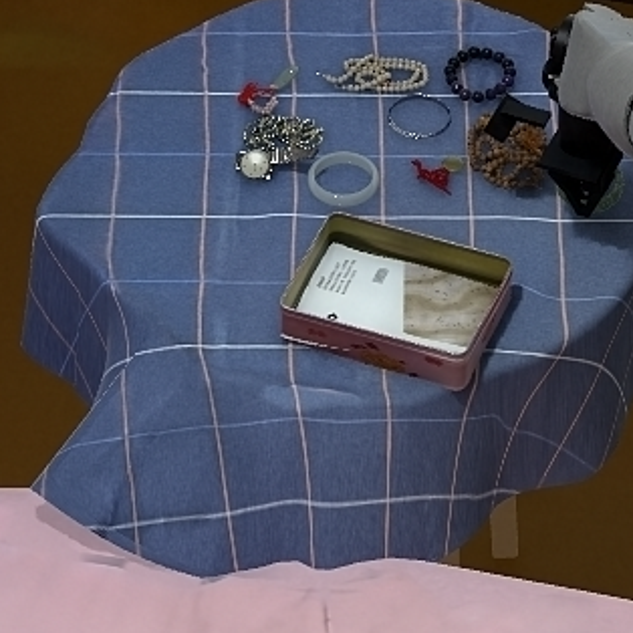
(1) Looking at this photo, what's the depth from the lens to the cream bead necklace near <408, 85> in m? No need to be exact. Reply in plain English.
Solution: I'd estimate 4.8 m.
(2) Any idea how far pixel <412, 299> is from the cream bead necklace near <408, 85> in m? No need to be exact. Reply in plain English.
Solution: Just about 0.3 m.
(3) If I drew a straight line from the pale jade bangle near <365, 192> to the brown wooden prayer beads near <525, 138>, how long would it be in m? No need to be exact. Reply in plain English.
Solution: The distance is about 0.2 m.
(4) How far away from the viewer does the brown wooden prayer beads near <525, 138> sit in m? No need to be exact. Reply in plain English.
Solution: Roughly 4.7 m from the viewpoint.
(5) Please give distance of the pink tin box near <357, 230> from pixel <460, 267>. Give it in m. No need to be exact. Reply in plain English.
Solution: They're about 0.1 m apart.
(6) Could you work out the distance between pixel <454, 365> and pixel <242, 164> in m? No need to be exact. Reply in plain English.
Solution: Looks like 0.4 m.
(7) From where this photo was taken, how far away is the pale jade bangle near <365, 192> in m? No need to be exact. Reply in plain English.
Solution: Estimated at 4.7 m.
